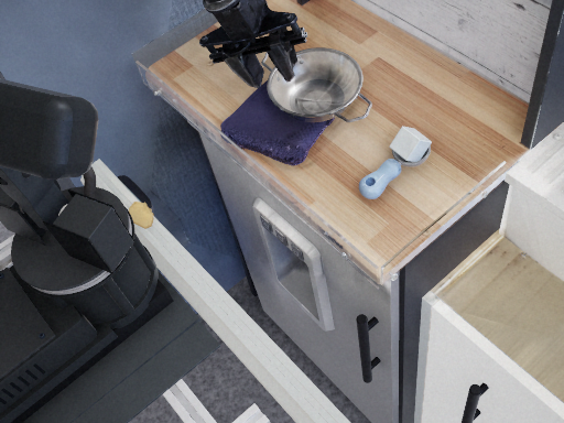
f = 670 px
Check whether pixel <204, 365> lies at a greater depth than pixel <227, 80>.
yep
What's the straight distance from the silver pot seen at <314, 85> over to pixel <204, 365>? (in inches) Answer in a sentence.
Going straight from the silver pot seen at <314, 85> to pixel <204, 365> covers 26.4 inches.
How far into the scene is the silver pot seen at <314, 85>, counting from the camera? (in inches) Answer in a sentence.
The camera depth at the silver pot seen at <314, 85> is 28.1 inches.
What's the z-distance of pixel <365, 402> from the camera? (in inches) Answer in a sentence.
Pixel <365, 402> lies at roughly 40.4 inches from the camera.
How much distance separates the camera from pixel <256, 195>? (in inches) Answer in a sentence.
The camera sees pixel <256, 195> at a depth of 31.6 inches.
